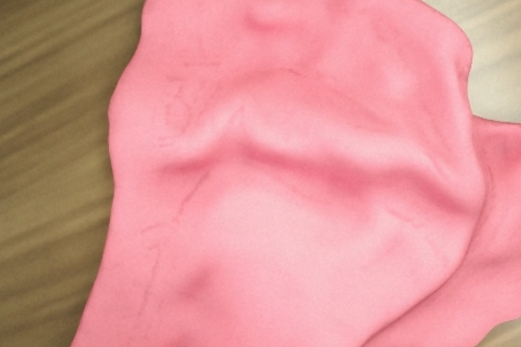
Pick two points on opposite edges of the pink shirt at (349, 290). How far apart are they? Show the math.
Actual size ≈ 17.7 cm
Edges: (111, 213), (486, 335)
Size in pixels = √((486 − 111)² + (335 − 213)²) = 394 px
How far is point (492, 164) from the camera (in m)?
0.324
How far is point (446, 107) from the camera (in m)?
0.282
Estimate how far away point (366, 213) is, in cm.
29.2
